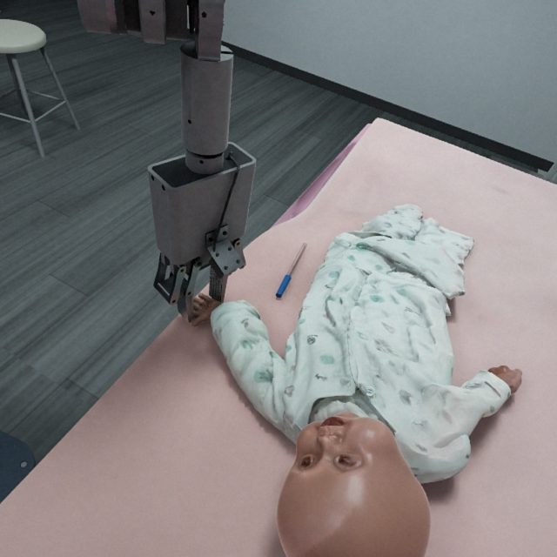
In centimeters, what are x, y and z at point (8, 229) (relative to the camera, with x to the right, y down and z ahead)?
(-104.3, -19.0, 159.5)

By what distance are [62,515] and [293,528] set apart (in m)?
0.209

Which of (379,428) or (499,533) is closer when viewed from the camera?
(379,428)

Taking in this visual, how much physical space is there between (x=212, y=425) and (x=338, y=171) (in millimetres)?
577

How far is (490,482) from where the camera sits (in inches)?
17.51

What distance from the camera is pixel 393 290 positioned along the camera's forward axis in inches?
21.36

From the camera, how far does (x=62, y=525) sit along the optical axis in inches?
14.11

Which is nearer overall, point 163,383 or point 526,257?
point 163,383

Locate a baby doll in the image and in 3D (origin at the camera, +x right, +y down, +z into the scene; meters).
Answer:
(342, 375), at (0.066, 0.101, 0.430)

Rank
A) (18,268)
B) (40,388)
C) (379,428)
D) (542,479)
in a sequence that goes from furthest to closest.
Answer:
(18,268), (40,388), (542,479), (379,428)

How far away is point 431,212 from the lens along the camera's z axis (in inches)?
30.90

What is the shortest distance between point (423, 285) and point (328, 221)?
22.4cm

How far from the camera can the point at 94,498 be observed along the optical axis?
37.6 centimetres

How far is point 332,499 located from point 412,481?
8.2 centimetres

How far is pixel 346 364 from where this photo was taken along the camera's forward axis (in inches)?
17.02

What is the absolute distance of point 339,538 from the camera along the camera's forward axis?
291 mm

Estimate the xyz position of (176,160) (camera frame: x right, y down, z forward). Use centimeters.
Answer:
(-9.4, -10.8, 37.9)

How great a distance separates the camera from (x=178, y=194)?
35.3cm
